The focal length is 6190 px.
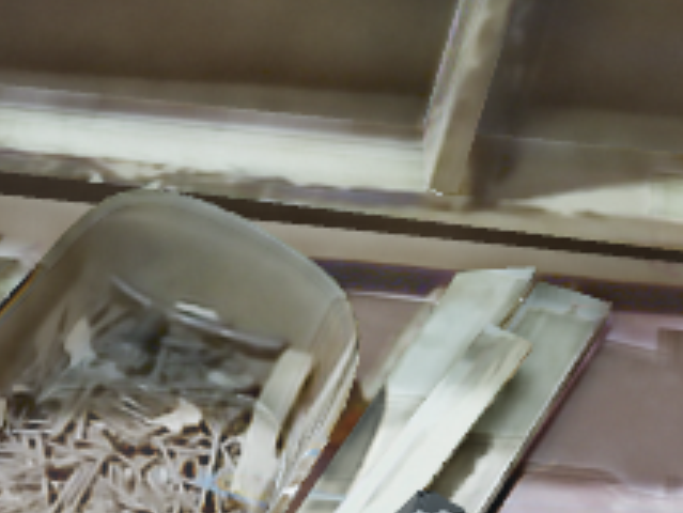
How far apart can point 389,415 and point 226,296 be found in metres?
0.089

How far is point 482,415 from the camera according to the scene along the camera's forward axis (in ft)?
8.880

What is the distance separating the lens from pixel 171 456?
2673 mm

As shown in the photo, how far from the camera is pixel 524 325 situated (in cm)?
277.4

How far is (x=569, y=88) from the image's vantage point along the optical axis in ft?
8.979

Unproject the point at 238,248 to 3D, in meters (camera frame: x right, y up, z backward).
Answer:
(-0.045, 0.003, -2.696)

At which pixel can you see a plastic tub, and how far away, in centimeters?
(91, 280), 269.8 centimeters

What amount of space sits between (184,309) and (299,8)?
0.144m

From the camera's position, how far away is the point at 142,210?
8.842 ft

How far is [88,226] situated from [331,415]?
142mm

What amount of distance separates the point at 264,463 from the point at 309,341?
5.6 centimetres

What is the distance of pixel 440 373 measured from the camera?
8.923 ft

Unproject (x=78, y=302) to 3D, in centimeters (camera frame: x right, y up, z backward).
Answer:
(-11.5, -2.0, -269.7)

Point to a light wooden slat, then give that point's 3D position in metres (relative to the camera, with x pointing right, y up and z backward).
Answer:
(402, 476), at (0.026, -0.095, -2.666)

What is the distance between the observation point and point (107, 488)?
2.655m

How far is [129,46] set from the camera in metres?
2.712
